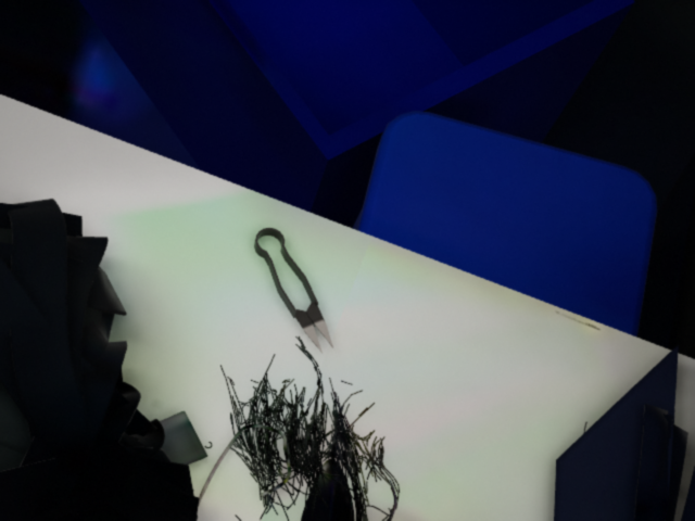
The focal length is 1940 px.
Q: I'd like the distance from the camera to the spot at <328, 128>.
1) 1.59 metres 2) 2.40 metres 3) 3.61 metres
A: 2)
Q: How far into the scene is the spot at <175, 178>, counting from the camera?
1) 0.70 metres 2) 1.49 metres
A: 2)
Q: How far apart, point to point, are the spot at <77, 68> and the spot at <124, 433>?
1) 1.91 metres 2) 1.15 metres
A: 2)
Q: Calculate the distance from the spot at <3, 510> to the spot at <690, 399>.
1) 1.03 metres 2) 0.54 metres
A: 2)
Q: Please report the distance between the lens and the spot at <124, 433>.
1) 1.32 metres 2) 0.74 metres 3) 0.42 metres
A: 1)
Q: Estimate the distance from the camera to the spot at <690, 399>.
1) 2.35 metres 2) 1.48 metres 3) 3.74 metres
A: 2)
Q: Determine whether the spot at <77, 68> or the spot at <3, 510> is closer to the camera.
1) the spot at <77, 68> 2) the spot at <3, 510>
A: 2)
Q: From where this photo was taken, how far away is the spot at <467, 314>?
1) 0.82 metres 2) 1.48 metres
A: 2)
